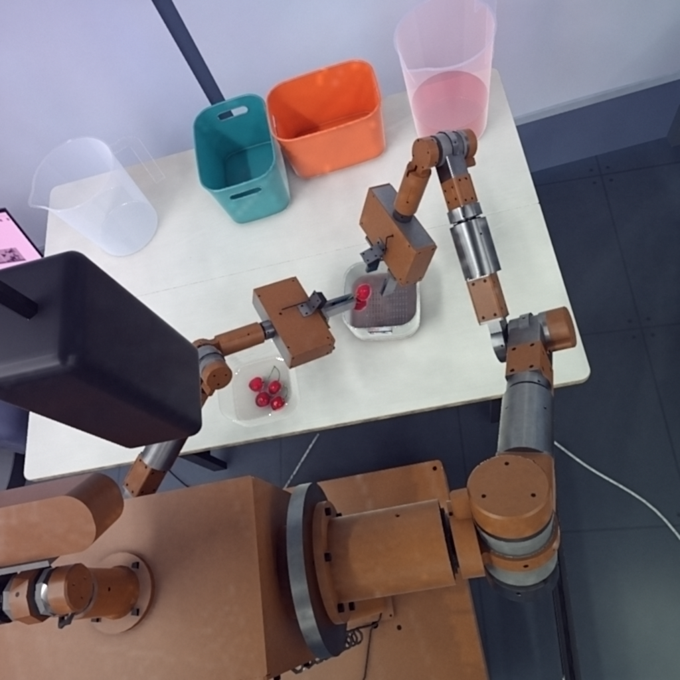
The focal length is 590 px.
the teal basket at x=244, y=186 depth value - 1.3 m.
camera range to point x=576, y=522 - 1.7 m.
the teal basket at x=244, y=186 → point x=495, y=383 length - 0.7 m.
lens-to-point x=216, y=131 distance - 1.4 m.
